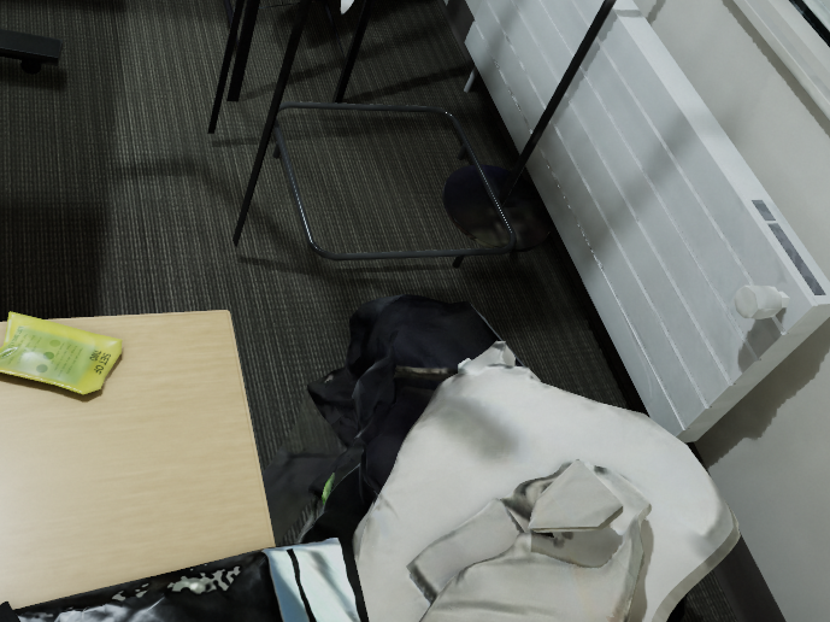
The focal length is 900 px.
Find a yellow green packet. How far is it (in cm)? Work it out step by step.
Location: (88, 368)
Endpoints: (3, 341), (110, 368)
Span in the image = sqrt((110 - 3)**2 + (368 - 341)**2) = 110 px
True span ~ 8.9 cm
Distance = focal length * true span / span in the image = 900 * 8.9 / 110 = 72.8 cm
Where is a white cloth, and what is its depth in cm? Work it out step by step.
Location: (557, 538)
Endpoints: (412, 576), (639, 576)
Span in the image = 639 - 412 = 227 px
True span ~ 29.1 cm
Distance = focal length * true span / span in the image = 900 * 29.1 / 227 = 115.4 cm
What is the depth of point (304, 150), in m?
2.129
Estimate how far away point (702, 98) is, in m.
1.704
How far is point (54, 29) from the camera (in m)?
2.155
